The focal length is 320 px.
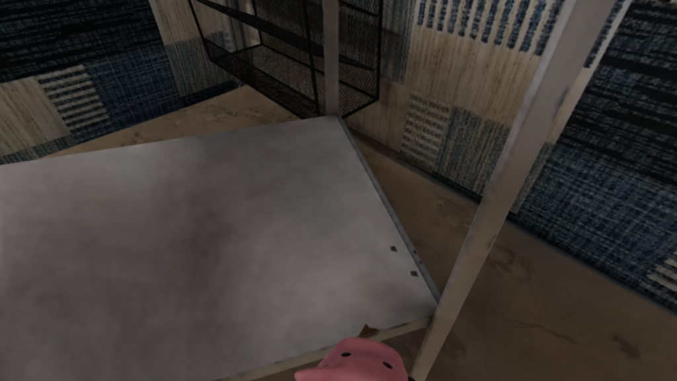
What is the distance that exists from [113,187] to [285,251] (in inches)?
5.39

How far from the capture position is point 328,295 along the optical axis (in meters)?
0.162

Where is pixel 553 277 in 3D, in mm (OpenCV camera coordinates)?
(234, 95, 353)

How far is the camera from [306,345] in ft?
0.472

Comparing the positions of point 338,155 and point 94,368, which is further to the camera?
point 338,155

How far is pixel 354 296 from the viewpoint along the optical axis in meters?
0.161

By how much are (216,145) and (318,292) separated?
0.519 feet

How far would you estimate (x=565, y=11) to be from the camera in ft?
0.205

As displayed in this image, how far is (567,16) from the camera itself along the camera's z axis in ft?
0.205

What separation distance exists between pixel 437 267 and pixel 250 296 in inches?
10.15

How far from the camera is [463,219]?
1.364 feet

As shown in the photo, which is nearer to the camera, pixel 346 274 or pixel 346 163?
pixel 346 274

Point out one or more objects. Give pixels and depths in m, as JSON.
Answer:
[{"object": "black mesh wire rack", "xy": [311, 47], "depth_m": 0.353}]

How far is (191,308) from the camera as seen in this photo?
0.157 metres

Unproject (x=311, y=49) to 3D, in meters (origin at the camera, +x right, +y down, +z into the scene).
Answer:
(-0.030, -0.154, 0.354)

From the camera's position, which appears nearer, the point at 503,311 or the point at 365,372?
the point at 365,372

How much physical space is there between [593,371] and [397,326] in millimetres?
258

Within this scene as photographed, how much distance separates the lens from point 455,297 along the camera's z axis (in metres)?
0.137
